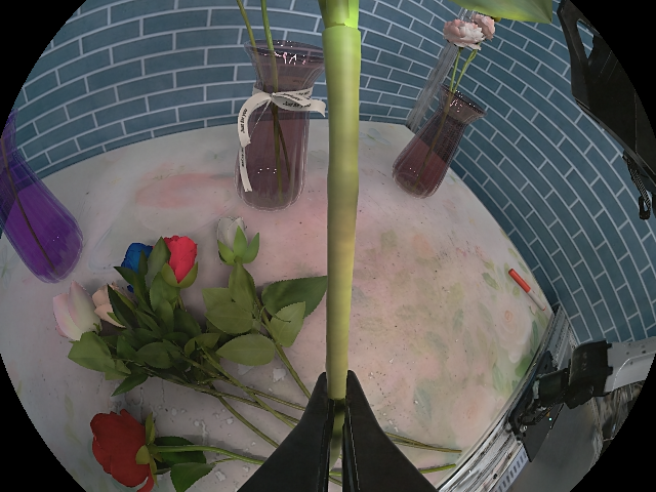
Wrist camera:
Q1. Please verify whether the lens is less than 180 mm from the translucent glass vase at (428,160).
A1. no

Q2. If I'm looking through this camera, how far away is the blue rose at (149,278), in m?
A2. 0.192 m

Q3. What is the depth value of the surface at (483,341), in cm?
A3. 29.4 cm

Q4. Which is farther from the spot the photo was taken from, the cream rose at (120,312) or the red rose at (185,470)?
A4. the cream rose

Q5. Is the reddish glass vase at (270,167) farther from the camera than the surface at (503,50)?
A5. no

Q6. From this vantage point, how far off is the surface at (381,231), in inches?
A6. 14.3 in

